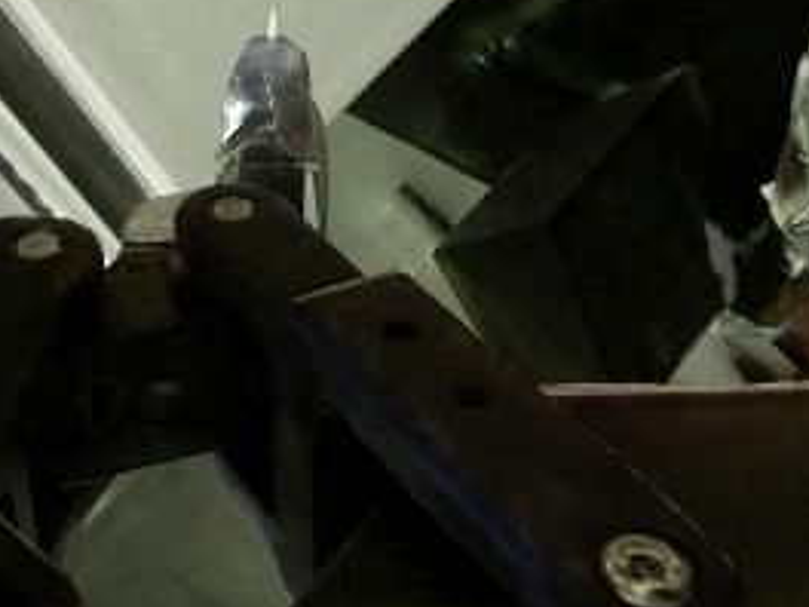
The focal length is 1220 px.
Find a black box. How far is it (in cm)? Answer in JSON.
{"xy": [586, 243], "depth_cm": 86.9}
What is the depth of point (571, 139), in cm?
97.7
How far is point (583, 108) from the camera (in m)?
1.043
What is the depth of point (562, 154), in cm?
95.9
